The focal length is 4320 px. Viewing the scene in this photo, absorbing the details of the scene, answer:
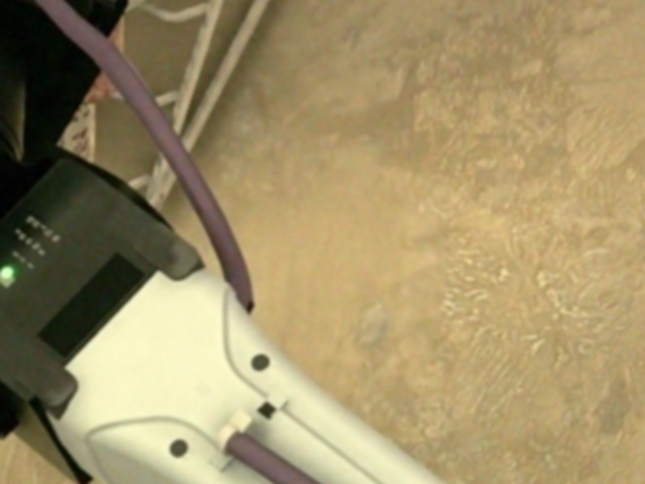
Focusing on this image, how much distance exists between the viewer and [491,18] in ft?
5.599

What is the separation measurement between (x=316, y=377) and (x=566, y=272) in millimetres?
105

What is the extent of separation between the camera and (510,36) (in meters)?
1.704

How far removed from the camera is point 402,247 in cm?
167.6

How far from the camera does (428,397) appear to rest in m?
1.656

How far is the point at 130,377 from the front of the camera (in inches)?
48.38

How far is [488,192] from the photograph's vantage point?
1.683 metres

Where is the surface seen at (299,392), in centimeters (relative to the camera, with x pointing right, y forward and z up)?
(-0.6, 121.6, -4.2)

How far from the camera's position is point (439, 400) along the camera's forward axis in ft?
5.431

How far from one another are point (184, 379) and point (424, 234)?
0.462 m

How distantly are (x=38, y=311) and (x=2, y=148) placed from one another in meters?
0.067

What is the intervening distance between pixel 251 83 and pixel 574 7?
0.131 m

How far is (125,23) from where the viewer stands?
5.616 ft

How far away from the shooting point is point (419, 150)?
1689 mm

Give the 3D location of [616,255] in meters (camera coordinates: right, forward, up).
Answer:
(0.113, 1.672, -0.005)

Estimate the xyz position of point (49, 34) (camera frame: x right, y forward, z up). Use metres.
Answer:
(-0.088, 1.390, 0.067)

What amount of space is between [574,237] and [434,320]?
2.50 inches
